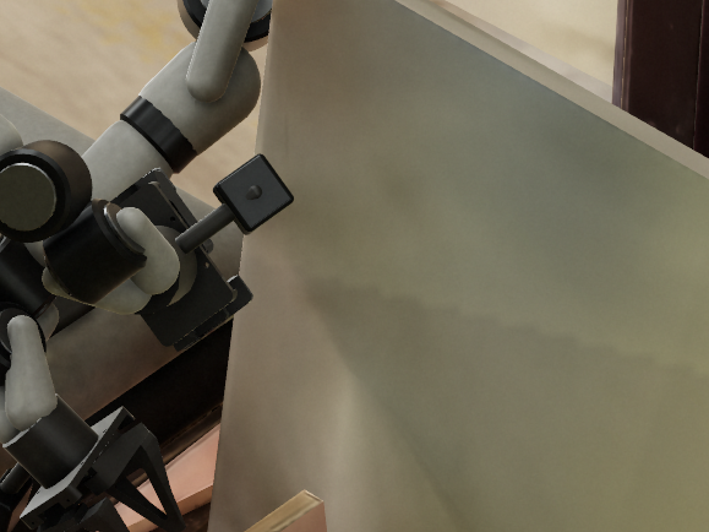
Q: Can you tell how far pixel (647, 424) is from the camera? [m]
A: 3.14
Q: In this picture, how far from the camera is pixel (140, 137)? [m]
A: 3.46
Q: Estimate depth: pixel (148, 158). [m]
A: 3.46
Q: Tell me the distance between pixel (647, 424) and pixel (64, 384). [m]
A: 0.67
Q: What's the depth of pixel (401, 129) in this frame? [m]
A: 3.19
